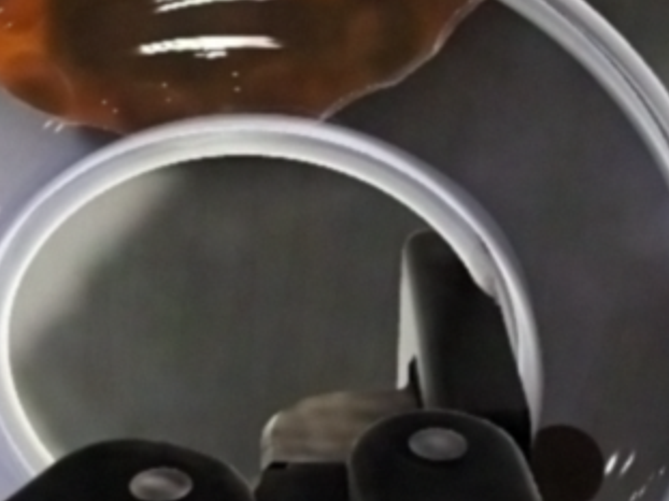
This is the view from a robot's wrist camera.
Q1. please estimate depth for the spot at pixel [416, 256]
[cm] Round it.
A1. 16

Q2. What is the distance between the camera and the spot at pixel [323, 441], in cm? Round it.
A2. 14

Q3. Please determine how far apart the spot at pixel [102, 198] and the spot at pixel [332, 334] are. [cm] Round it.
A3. 3

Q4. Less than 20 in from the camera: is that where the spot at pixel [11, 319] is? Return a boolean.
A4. True

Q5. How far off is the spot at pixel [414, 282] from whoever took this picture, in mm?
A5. 161

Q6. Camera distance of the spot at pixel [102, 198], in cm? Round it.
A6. 24

